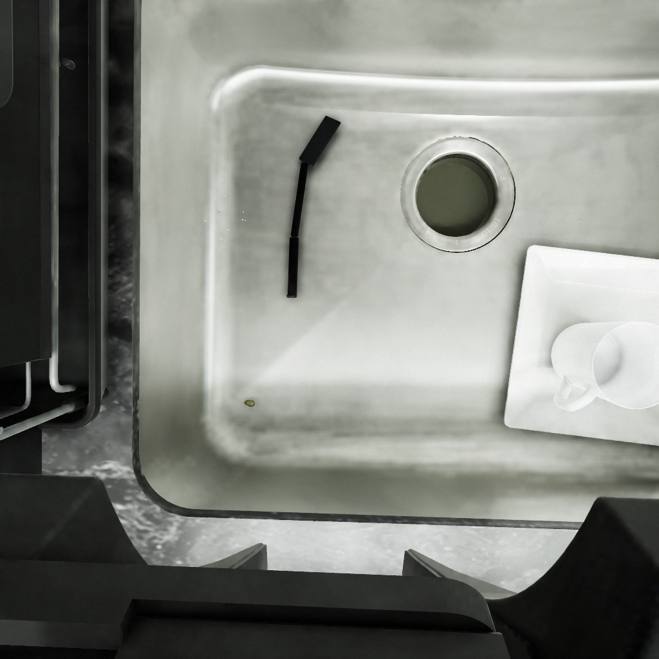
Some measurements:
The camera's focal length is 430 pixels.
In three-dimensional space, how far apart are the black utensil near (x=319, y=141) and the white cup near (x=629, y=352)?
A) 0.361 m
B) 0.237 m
A
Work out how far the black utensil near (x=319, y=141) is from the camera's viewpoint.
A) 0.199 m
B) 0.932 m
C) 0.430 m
C
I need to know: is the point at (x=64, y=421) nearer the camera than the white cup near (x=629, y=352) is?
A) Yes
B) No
A
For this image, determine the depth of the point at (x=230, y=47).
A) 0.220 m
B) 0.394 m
B
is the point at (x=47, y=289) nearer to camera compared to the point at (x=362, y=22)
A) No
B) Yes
B
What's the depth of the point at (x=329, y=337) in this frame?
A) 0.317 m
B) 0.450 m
B
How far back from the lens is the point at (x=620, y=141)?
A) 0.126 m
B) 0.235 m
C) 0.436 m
C
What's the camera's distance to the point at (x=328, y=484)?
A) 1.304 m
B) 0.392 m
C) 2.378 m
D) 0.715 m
B
